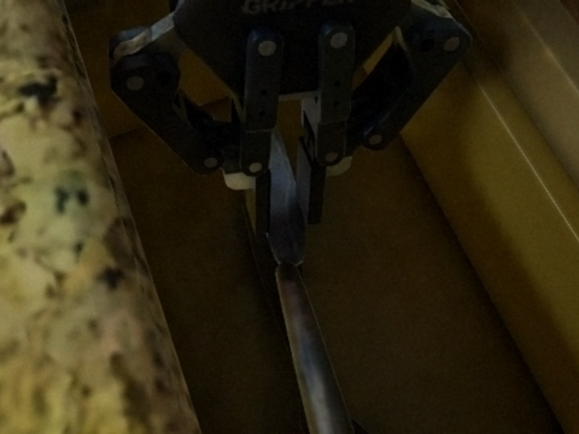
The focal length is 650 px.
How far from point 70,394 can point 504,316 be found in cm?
24.0

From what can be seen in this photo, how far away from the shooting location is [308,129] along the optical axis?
27.6cm

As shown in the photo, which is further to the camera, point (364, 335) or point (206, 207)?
point (206, 207)

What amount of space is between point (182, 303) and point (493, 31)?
0.651 feet

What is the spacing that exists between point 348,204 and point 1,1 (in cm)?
21.4

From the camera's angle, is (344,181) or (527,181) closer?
(527,181)

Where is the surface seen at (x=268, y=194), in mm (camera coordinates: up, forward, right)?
(10, 278, -9)

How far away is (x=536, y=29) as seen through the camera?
0.793ft

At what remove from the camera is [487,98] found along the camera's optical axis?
26.5 centimetres

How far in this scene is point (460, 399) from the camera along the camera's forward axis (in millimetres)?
317

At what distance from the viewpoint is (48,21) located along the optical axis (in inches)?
7.69

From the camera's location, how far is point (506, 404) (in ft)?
1.036

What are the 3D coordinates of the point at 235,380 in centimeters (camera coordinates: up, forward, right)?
(-8.2, 32.4, -2.7)

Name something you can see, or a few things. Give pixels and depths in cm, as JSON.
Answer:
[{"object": "dinner knife", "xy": [306, 338], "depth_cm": 26.6}]

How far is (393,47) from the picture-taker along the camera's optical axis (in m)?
0.264

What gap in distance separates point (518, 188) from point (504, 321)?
9.1 centimetres

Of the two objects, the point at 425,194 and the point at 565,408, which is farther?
the point at 425,194

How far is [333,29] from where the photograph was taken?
21.9 centimetres
